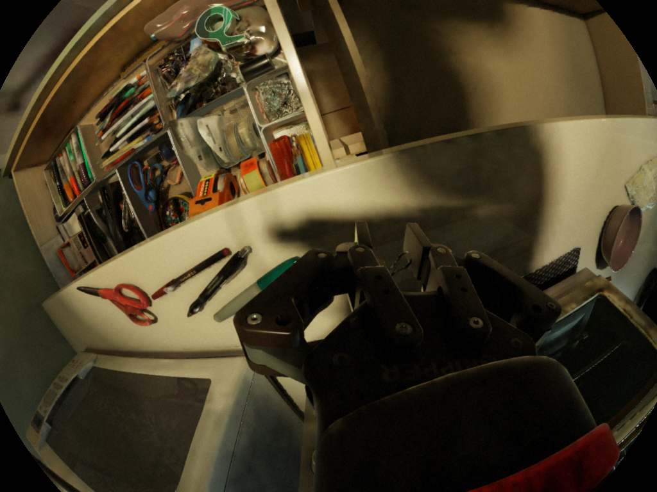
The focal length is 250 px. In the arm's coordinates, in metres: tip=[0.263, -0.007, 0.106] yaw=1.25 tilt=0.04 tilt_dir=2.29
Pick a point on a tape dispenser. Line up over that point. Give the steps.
Tape dispenser: at (207, 23)
Going straight down, the gripper lands at: (370, 205)
Error right in the image ≈ -0.220 m
Error up in the image ≈ 0.258 m
Image right, in the arm's axes = (cos(yaw), sin(yaw)) = (cos(1.25), sin(1.25)) = (0.315, 0.949)
Image up, in the arm's axes = (-sin(yaw), cos(yaw)) = (-0.949, 0.315)
Move = error right * image right + error up * image up = -0.220 * (0.315, 0.949) + 0.258 * (-0.949, 0.315) = (-0.314, -0.128) m
Goal = tip + move = (0.263, -0.007) + (-0.314, -0.128) = (-0.051, -0.135) m
Distance to move = sqrt((-0.314)^2 + (-0.128)^2) = 0.339 m
Already lined up (within 0.02 m)? 0.339 >= 0.02, so no
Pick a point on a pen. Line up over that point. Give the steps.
Pen: at (216, 257)
Going straight down, the gripper lands at: (370, 205)
Error right in the image ≈ -0.154 m
Error up in the image ≈ -0.051 m
Image right, in the arm's axes = (cos(yaw), sin(yaw)) = (cos(1.25), sin(1.25)) = (0.315, 0.949)
Image up, in the arm's axes = (-sin(yaw), cos(yaw)) = (-0.949, 0.315)
Move = error right * image right + error up * image up = -0.154 * (0.315, 0.949) + (-0.051) * (-0.949, 0.315) = (0.000, -0.162) m
Goal = tip + move = (0.263, -0.007) + (0.000, -0.162) = (0.263, -0.169) m
Distance to move = sqrt(0.000^2 + (-0.162)^2) = 0.162 m
Already lined up (within 0.02 m)? 0.162 >= 0.02, so no
